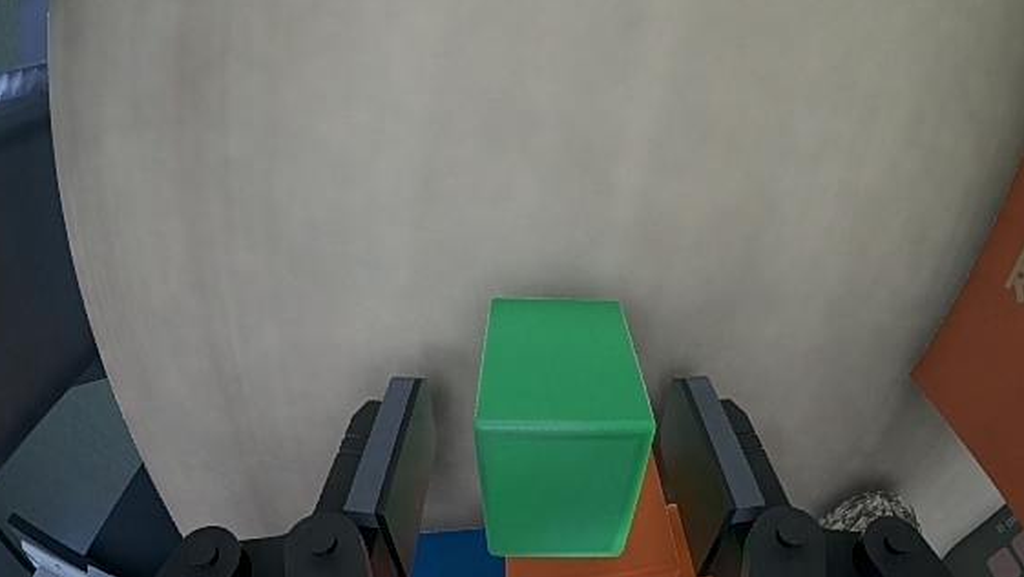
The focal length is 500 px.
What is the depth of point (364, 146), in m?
0.091
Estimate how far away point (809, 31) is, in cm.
7.9
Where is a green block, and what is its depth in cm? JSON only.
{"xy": [546, 406], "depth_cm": 7.6}
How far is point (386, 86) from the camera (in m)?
0.086
